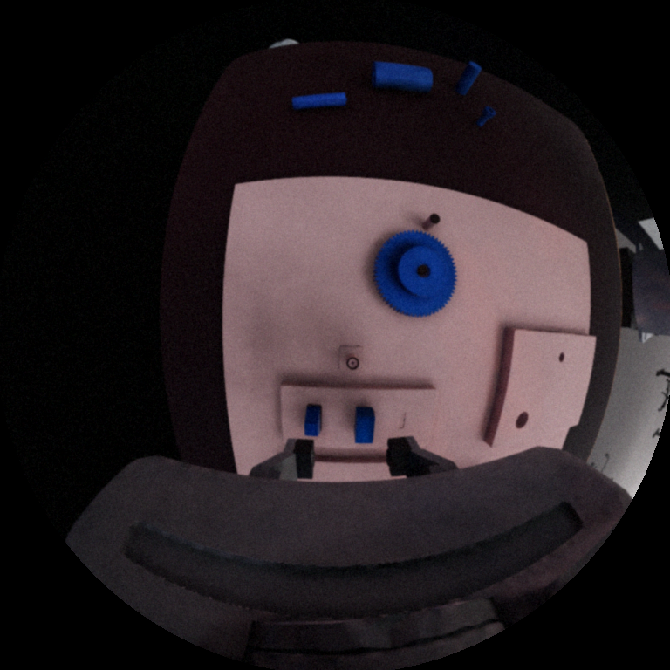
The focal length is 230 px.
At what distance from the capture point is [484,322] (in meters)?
0.162

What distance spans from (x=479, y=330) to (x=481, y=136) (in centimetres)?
20.7

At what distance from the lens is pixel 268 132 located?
0.508 feet

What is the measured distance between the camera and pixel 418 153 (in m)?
0.154

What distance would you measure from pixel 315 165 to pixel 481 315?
0.598 ft

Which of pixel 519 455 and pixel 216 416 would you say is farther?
pixel 216 416

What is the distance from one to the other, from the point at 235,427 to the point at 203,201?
20.3 cm

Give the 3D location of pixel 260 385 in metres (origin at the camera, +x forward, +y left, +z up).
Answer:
(0.172, 0.058, -0.039)

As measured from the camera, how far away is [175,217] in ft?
0.545

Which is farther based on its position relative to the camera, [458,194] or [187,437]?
[187,437]

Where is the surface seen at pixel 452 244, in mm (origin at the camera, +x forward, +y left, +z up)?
(156, -91, 70)

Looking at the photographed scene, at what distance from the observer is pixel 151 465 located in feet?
0.216

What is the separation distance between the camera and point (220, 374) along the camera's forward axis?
0.180 meters

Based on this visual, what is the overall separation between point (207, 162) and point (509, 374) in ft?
1.088

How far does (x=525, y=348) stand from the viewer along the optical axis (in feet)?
0.488

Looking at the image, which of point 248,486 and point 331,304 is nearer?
point 248,486

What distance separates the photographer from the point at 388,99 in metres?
0.146
